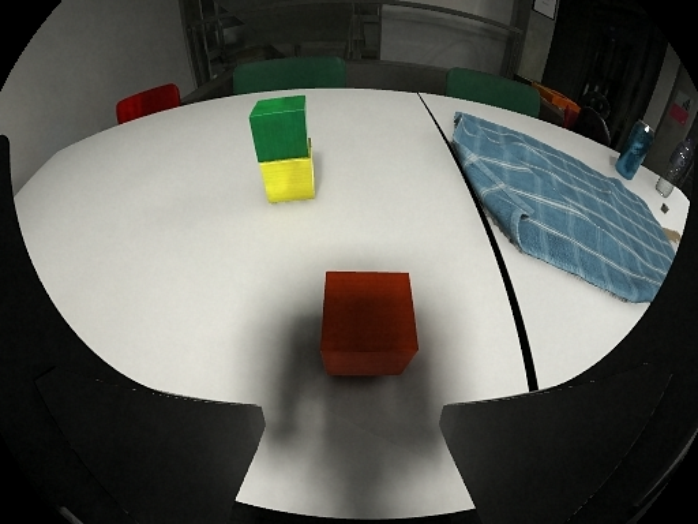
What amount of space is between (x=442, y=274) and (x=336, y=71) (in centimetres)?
96.1

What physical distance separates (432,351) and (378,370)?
0.155ft

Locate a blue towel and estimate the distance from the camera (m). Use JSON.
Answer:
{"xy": [588, 239], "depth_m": 0.249}

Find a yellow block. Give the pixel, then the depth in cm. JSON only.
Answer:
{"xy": [300, 172], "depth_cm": 25.2}

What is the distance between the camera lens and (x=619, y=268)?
22.0 centimetres

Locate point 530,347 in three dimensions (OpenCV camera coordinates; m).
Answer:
(0.147, 0.069, 0.174)

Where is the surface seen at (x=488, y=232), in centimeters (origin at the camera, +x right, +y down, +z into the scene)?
(15.3, -3.2, 26.5)

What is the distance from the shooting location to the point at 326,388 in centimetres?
16.2

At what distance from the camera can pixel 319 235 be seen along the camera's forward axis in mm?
247

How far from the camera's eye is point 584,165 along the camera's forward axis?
396 mm

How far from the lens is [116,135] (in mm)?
516

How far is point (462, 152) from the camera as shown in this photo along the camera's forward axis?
1.057 ft

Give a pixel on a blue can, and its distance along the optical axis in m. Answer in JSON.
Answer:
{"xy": [629, 152], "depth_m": 0.367}

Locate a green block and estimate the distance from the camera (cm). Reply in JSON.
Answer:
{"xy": [270, 134], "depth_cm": 21.7}

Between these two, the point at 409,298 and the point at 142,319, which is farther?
the point at 142,319

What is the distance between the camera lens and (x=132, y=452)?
2.7 cm

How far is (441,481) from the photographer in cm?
12.0

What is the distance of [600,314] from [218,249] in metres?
0.396

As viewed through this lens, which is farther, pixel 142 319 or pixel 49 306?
pixel 142 319

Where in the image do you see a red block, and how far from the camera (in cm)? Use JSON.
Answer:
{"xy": [383, 332], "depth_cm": 13.4}

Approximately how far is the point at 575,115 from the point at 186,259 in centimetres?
170.9

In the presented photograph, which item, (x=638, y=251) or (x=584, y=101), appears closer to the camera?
(x=638, y=251)
